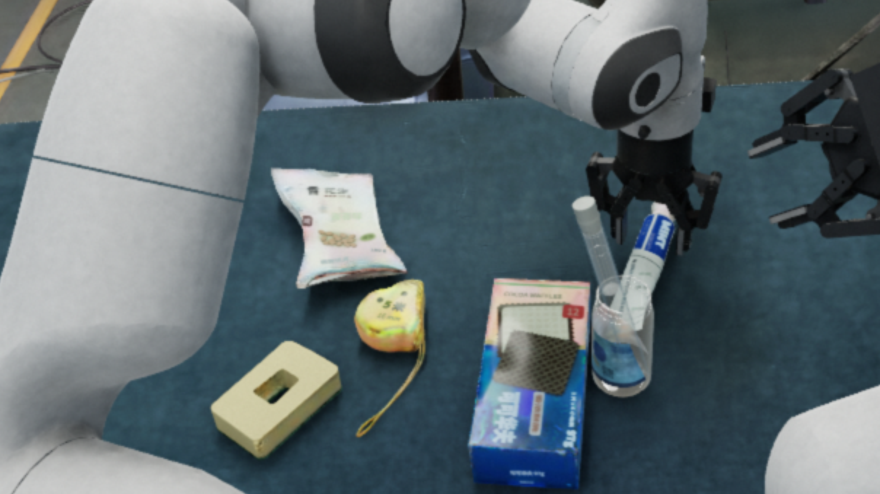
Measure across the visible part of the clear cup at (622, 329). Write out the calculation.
Actual size ≈ 11.8 cm
Edge pixels: (622, 275), (622, 396)
Apparent size = 396 - 275 = 121 px
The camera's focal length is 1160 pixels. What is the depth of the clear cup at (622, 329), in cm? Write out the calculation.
Distance = focal length · actual size / apparent size = 1160 · 11.8 / 121 = 113.1 cm
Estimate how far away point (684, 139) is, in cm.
112.2
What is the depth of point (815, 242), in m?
1.27
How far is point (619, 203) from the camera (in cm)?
120.2
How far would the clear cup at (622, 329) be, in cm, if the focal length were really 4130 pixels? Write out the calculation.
Distance = focal length · actual size / apparent size = 4130 · 11.8 / 121 = 402.8 cm
